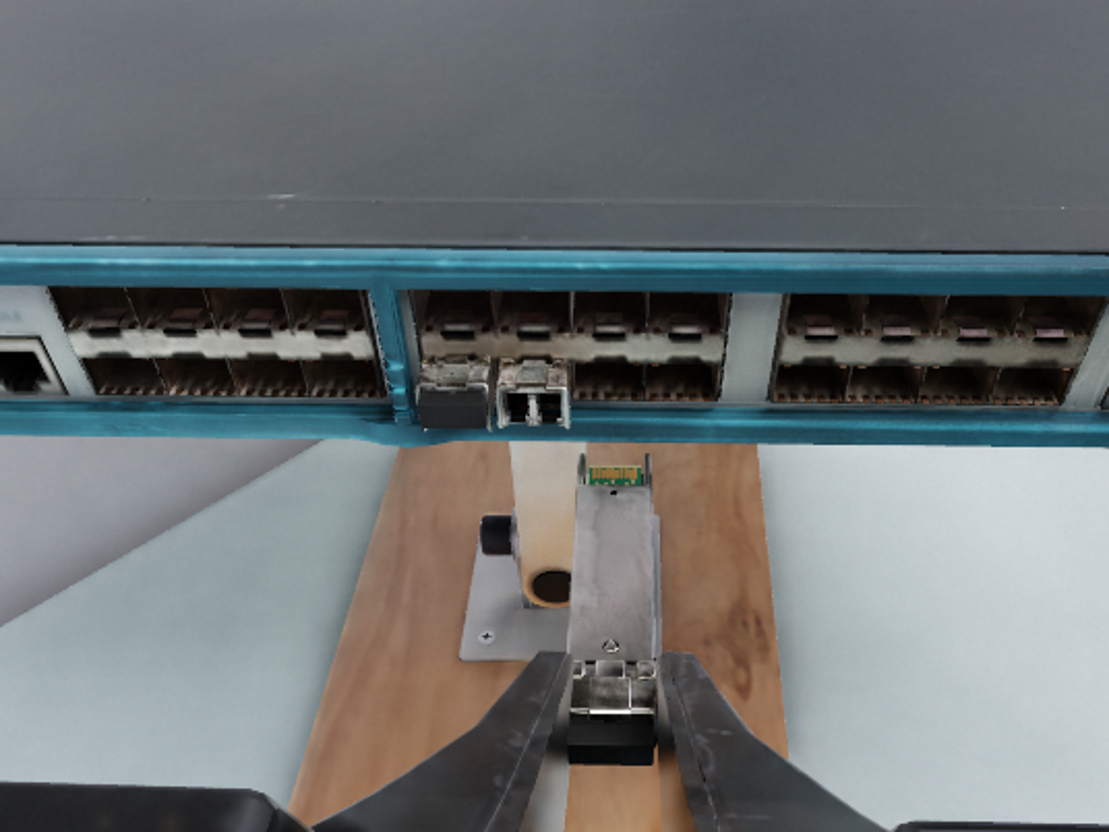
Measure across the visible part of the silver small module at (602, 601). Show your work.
Real size ~ 1.3 cm
Endpoints: (569, 602), (653, 600)
Apparent size = sqrt((653 - 569)**2 + (602 - 600)**2) = 84 px
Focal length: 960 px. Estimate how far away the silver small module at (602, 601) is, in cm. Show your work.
Depth = focal length * real size / apparent size = 960 * 1.3 / 84 = 14.9 cm
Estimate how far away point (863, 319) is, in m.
0.18
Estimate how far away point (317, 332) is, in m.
0.18
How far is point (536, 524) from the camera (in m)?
0.41
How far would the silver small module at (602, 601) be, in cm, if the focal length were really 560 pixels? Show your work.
Depth = focal length * real size / apparent size = 560 * 1.3 / 84 = 8.7 cm
